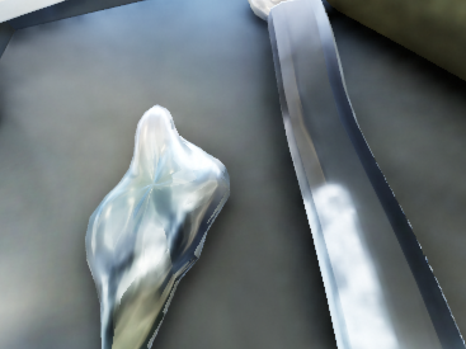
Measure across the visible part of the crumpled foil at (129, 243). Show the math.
Physical size ≈ 3.0 cm
Edges: (88, 222), (186, 272)
Size in the image = √((186 - 88)² + (272 - 222)²) = 110 px
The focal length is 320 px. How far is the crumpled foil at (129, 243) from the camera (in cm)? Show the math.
Distance from the camera = focal length · physical size / size in the image = 320 · 3.0 / 110 = 8.7 cm
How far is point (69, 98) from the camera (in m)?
0.137
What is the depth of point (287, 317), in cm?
7.6
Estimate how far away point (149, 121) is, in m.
0.103
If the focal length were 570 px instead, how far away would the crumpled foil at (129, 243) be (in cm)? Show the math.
Distance from the camera = focal length · physical size / size in the image = 570 · 3.0 / 110 = 15.5 cm
